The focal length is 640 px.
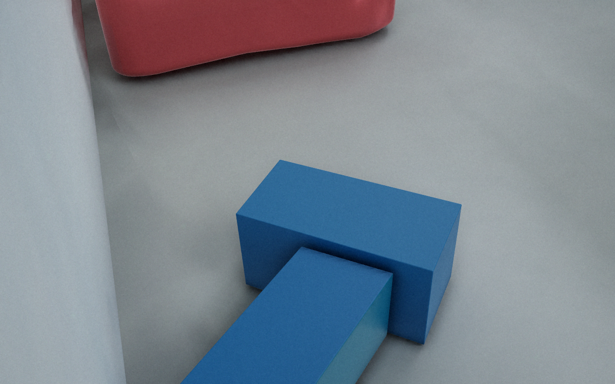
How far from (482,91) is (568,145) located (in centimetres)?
7.1

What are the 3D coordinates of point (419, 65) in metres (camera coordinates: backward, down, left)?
(-0.425, -0.085, -0.075)

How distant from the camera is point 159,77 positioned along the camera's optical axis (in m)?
0.433

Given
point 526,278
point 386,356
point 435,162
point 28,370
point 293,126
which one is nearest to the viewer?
point 28,370

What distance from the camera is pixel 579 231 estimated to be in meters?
0.290

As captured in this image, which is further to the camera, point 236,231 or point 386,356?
point 236,231

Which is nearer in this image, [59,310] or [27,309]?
[27,309]

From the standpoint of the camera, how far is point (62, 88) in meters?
0.269

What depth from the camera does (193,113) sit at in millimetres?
393

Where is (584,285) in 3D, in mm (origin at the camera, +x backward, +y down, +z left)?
(-265, 39, -115)

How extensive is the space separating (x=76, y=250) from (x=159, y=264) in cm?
9.0

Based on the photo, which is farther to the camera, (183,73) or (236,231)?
(183,73)

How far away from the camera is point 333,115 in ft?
1.251

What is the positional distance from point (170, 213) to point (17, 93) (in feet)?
0.504

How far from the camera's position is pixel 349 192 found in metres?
0.257

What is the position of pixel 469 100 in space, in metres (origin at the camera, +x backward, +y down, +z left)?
(-0.386, -0.056, -0.098)

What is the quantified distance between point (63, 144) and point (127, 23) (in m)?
0.191

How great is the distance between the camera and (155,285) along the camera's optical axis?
279mm

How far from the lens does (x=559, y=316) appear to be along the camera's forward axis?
25.3cm

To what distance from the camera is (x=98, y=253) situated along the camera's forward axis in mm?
254

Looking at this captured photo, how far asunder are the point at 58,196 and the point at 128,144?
0.180m

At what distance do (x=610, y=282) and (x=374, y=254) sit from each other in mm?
110

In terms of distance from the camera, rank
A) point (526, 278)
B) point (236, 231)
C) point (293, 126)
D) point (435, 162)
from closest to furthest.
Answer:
point (526, 278), point (236, 231), point (435, 162), point (293, 126)
